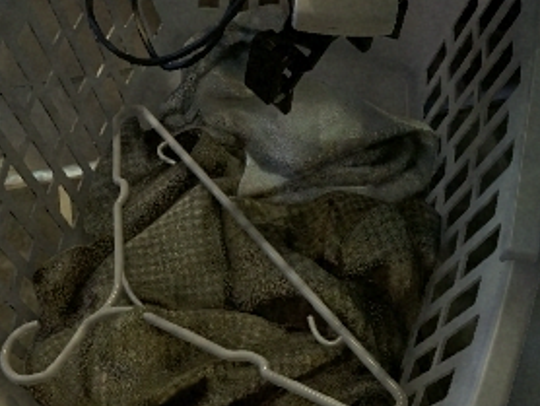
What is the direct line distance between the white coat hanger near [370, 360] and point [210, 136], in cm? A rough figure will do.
28 centimetres.

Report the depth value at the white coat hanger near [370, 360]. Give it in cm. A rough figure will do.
58 centimetres.

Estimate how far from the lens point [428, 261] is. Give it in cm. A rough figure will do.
69 centimetres.

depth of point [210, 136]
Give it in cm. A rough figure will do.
77 centimetres.

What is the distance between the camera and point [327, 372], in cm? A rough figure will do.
65 centimetres.

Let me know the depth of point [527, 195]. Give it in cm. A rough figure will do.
54 centimetres.

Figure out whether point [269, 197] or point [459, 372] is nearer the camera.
Point [459, 372].

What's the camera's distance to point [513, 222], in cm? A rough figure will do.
53 centimetres.

